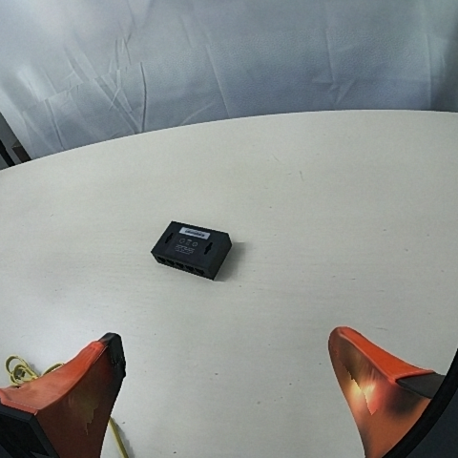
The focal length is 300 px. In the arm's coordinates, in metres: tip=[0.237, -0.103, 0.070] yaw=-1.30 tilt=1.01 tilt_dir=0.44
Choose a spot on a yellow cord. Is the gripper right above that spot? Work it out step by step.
Yellow cord: pixel (29, 369)
Where the gripper would land: (265, 396)
Gap right in the image: about -0.272 m
Gap up in the image: about 0.014 m
Image right, in the arm's axes = (cos(yaw), sin(yaw)) = (cos(-1.30), sin(-1.30)) = (0.267, -0.964)
Image up, in the arm's axes = (-sin(yaw), cos(yaw)) = (0.964, 0.267)
Move = gap right * image right + gap up * image up = -0.272 * (0.267, -0.964) + 0.014 * (0.964, 0.267) = (-0.059, 0.266) m
New position = tip + move = (0.237, -0.103) + (-0.059, 0.266) = (0.178, 0.163) m
Distance to move = sqrt((-0.059)^2 + 0.266^2) = 0.272 m
Lined up (within 0.02 m)? 0.272 >= 0.02, so no
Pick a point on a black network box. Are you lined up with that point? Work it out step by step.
Black network box: pixel (197, 257)
Where the gripper would land: (265, 396)
Gap right in the image: about -0.062 m
Gap up in the image: about 0.152 m
Image right, in the arm's axes = (cos(yaw), sin(yaw)) = (cos(-1.30), sin(-1.30)) = (0.267, -0.964)
Image up, in the arm's axes = (-sin(yaw), cos(yaw)) = (0.964, 0.267)
Move = gap right * image right + gap up * image up = -0.062 * (0.267, -0.964) + 0.152 * (0.964, 0.267) = (0.130, 0.100) m
New position = tip + move = (0.237, -0.103) + (0.130, 0.100) = (0.367, -0.003) m
Distance to move = sqrt(0.130^2 + 0.100^2) = 0.164 m
Lined up (within 0.02 m)? 0.164 >= 0.02, so no
